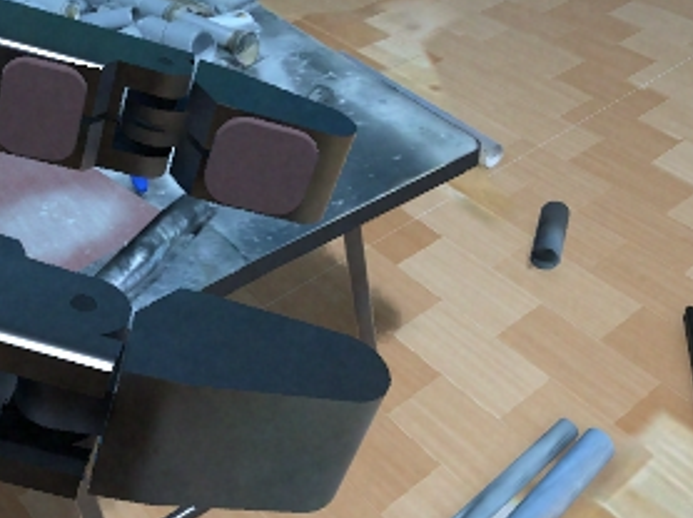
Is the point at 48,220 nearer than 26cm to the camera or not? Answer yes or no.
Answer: no
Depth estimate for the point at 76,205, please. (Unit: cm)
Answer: 60.7
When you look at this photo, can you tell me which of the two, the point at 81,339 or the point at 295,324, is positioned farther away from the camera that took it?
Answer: point at 295,324
